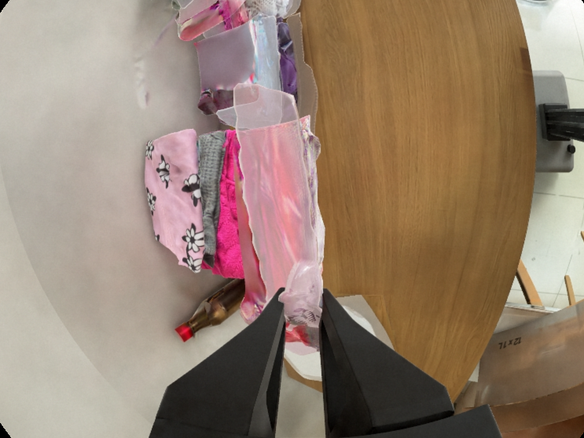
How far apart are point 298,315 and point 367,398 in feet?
0.183

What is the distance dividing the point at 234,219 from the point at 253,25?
264mm

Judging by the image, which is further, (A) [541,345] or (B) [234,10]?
(A) [541,345]

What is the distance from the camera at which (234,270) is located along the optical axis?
1.061 ft

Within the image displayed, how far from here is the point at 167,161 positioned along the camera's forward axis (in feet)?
0.952

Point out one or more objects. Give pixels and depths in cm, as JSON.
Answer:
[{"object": "brown bottle", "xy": [214, 307], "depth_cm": 43.3}, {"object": "bagged pink garment", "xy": [289, 211], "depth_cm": 9.5}, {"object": "folded grey garment", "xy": [214, 155], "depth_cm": 26.5}]

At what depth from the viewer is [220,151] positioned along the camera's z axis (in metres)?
0.266

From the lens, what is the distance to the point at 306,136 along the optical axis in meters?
0.094

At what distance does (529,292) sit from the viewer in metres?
0.520

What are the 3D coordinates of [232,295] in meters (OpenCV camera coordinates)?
(-0.119, 0.151, 0.466)

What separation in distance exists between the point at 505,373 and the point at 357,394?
0.715 m

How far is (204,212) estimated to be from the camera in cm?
28.2

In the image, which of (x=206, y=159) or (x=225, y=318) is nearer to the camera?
(x=206, y=159)

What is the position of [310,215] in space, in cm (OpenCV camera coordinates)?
(0.7, -0.1, 9.6)

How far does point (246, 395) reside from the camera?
4.0 cm

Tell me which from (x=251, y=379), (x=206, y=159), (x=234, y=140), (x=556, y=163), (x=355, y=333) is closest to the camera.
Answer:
(x=251, y=379)

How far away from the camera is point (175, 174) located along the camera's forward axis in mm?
287

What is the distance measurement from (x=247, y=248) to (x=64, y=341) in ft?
1.256
